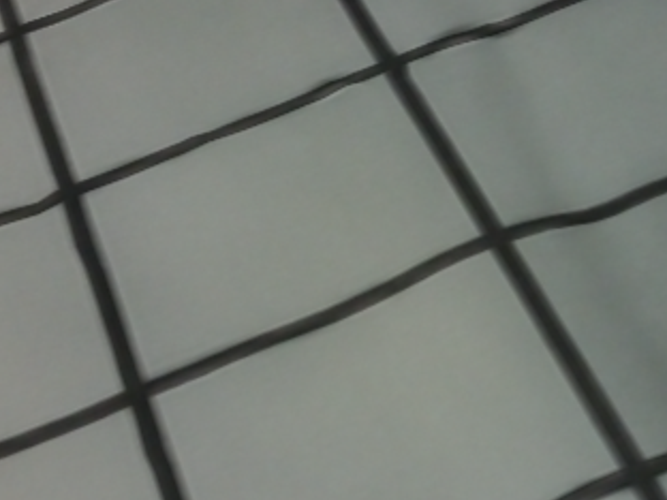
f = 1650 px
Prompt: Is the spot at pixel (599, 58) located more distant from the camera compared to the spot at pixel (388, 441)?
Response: Yes.

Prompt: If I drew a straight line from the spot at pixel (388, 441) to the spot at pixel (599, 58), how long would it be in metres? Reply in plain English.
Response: approx 0.068m

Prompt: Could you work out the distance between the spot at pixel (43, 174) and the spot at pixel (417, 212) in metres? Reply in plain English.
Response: About 0.056m.

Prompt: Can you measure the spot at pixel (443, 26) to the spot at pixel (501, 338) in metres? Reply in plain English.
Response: Estimated: 0.061m.

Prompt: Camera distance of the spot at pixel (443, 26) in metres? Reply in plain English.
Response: 0.236m from the camera.

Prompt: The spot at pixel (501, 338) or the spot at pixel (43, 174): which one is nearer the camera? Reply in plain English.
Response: The spot at pixel (501, 338) is closer.

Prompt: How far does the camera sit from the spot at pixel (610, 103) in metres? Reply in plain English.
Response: Approximately 0.219m.

